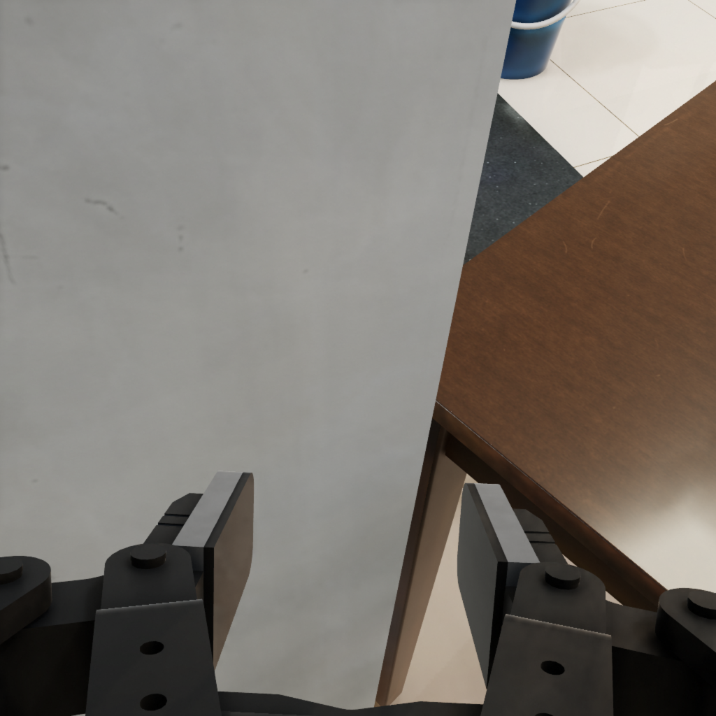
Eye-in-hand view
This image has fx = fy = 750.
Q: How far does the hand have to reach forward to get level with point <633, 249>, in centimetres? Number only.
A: 37.0
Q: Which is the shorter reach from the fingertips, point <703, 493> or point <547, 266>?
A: point <703, 493>
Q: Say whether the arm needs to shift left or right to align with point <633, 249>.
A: right
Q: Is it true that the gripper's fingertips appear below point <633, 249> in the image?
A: yes
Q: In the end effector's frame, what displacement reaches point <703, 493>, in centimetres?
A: 17.6 right, 8.2 down, 22.9 forward
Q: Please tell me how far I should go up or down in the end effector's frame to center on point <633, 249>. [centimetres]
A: 3.6 up
